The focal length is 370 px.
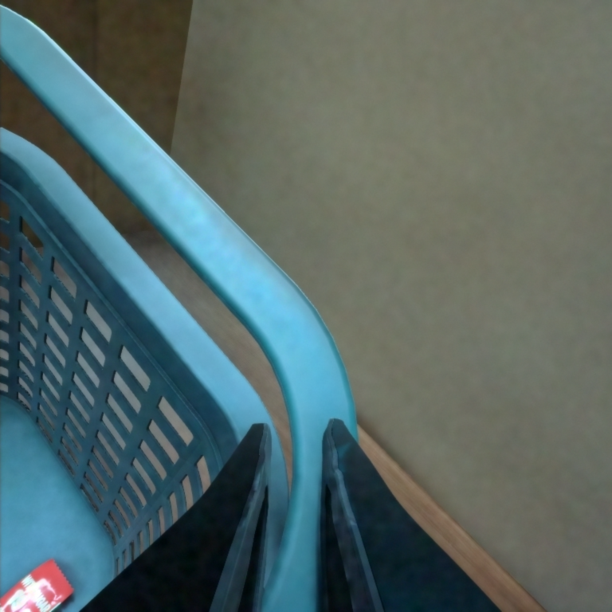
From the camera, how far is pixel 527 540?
1.432 feet

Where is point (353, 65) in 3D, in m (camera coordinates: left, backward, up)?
(-0.043, -0.335, 0.218)

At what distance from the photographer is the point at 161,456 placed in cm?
19.8

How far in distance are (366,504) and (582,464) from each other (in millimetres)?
418

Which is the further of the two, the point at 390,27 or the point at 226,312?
the point at 226,312

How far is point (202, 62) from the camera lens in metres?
0.429

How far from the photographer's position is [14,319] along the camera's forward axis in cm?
26.5

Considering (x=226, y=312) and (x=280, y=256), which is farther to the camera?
(x=226, y=312)

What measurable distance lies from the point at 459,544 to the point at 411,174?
17.81 inches

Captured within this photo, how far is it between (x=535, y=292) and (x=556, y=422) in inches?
5.39

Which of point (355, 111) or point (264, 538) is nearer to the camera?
point (264, 538)

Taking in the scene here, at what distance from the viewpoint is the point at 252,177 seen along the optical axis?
45.4cm

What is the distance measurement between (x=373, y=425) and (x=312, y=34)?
1.491 feet

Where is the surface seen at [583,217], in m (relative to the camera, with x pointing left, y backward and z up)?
(-0.213, -0.284, 0.068)

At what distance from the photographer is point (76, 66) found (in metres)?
0.151

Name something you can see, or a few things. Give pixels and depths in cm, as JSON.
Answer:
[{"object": "plastic basket", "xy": [211, 242], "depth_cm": 12.1}]

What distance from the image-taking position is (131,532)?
25.2 cm

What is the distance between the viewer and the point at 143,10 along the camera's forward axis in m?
0.378
